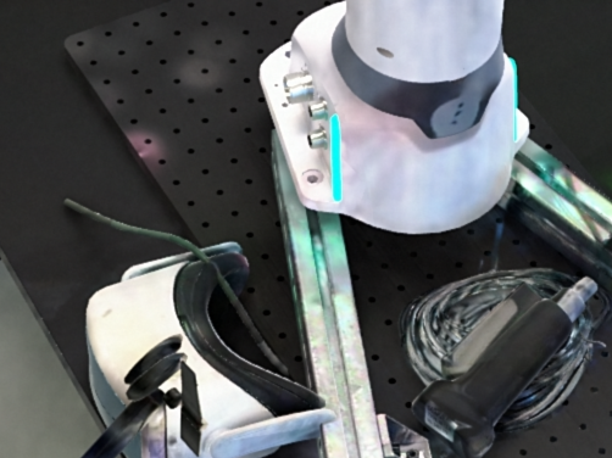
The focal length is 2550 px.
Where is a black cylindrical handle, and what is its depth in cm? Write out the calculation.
Location: (493, 375)
Opposite edges: (471, 330), (536, 375)
Span in the image = sqrt((536 - 471)**2 + (375 - 330)**2) = 79 px
Real span ~ 5.6 cm
Distance = focal length * real span / span in the image = 2550 * 5.6 / 79 = 180.8 cm
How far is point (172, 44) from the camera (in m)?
2.066
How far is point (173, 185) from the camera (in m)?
1.967
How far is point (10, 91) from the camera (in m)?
2.045
